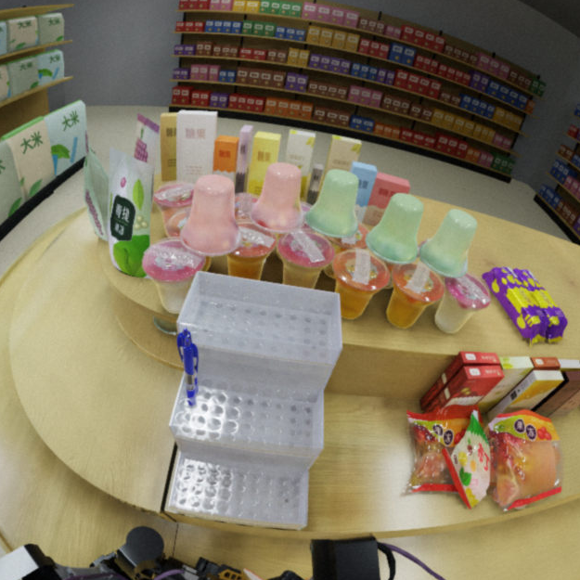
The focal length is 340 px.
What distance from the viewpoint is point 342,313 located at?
51.5cm

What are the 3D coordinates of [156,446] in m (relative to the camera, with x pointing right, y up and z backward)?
(-0.214, -0.248, -0.464)

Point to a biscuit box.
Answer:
(525, 395)

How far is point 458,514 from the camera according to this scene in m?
0.426

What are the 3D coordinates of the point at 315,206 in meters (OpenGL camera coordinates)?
(0.039, 0.131, -0.512)

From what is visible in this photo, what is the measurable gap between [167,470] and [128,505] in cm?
18.6

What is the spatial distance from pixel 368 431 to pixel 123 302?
1.778 ft

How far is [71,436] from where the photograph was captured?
0.438 meters

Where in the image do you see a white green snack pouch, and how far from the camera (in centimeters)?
(134, 243), 48.2 centimeters

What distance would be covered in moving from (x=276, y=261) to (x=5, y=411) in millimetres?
727

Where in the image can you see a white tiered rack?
(292, 356)

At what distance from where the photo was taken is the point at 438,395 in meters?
0.522

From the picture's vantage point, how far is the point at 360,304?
1.624 ft

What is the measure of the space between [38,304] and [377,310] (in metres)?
0.720

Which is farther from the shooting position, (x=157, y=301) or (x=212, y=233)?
(x=157, y=301)

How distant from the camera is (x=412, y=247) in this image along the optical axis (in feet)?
1.564

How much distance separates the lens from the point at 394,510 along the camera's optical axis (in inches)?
17.11

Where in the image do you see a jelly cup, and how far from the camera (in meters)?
(470, 299), 0.458 meters

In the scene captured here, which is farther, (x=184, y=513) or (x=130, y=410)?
(x=130, y=410)

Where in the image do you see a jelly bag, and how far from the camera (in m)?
[542, 470], 0.419 m

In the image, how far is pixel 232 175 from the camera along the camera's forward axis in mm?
730

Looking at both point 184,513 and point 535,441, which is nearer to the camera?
point 184,513
